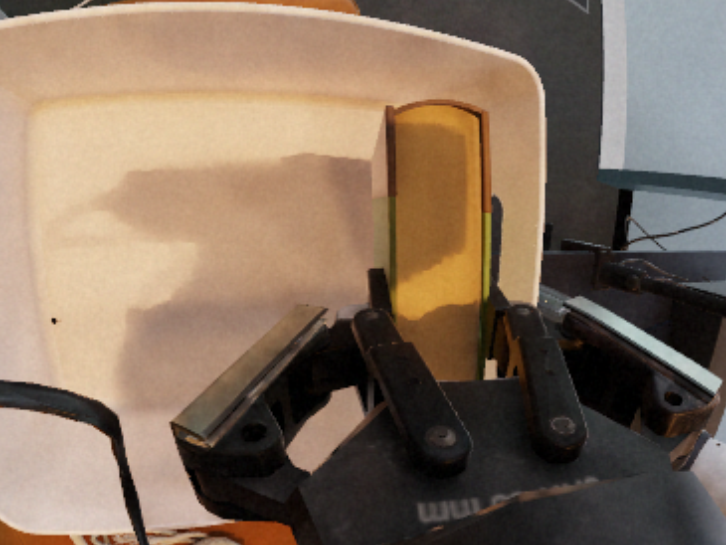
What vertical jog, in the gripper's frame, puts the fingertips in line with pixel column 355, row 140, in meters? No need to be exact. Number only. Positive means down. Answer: -0.04
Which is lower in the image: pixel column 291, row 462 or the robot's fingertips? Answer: pixel column 291, row 462
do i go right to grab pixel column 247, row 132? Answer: no
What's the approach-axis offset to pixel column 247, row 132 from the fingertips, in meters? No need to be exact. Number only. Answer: 0.19
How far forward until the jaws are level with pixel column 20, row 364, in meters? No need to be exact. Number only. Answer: 0.03
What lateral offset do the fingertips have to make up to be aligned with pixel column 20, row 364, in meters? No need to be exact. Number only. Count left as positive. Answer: 0.28
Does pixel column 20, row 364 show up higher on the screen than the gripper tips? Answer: no
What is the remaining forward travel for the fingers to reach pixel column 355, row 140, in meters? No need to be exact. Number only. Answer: 0.23
